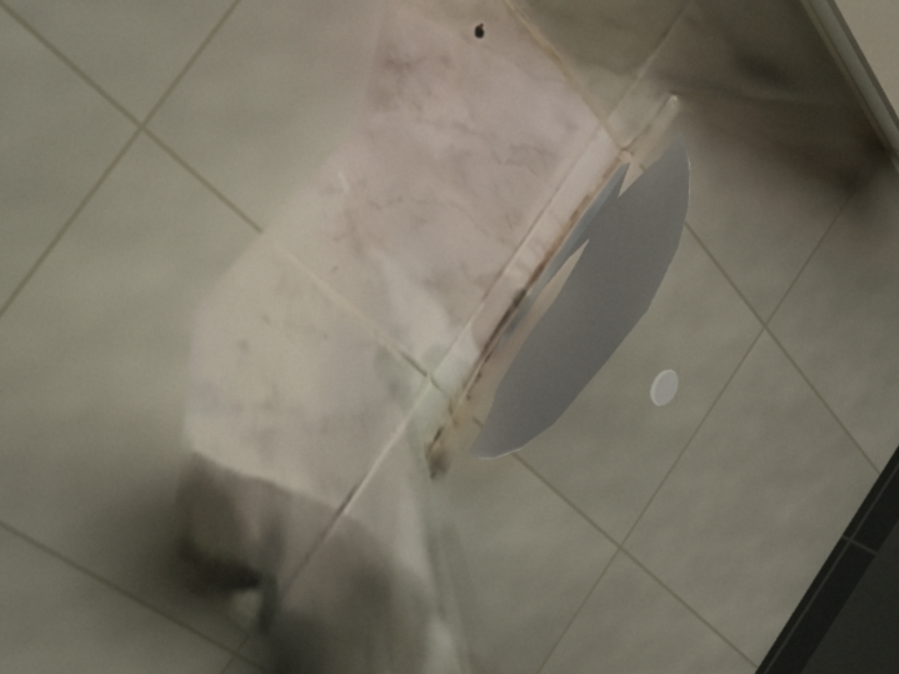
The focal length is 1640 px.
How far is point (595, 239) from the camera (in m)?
1.666
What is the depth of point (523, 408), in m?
1.674
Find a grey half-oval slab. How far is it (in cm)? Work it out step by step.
Location: (629, 286)
Edges: (477, 457), (688, 159)
Size in pixels = √((688 − 477)² + (457 − 159)²) = 365 px
Real size ≈ 38.5 cm
Distance = focal length × real size / size in pixels = 1640 × 38.5 / 365 = 173.0 cm
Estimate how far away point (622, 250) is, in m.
1.698
